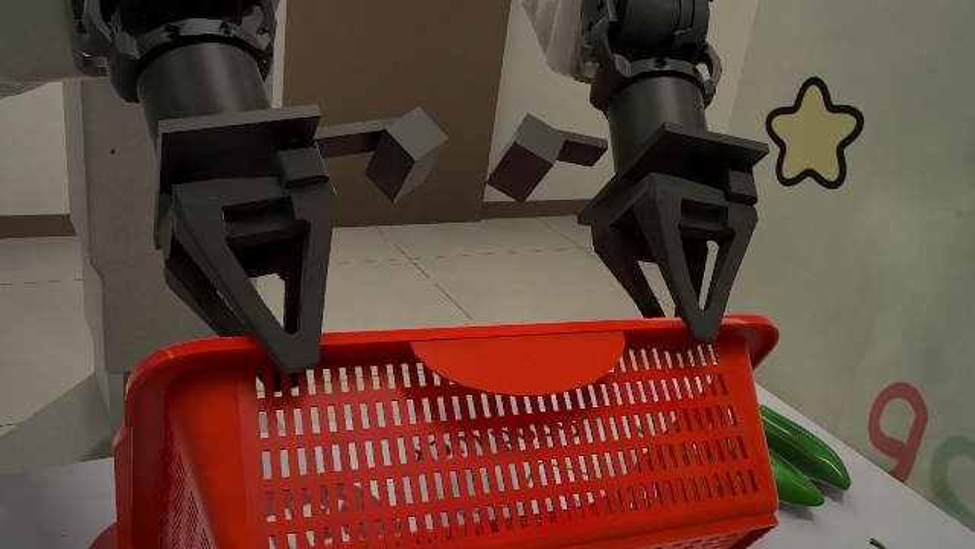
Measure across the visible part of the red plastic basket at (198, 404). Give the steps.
Physical size: about 31.9 cm
Edges: (118, 431), (764, 431)
Size in pixels = 764 - 118 = 646 px
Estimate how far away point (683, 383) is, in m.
0.435
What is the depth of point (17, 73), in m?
0.451
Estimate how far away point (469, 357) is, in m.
0.375
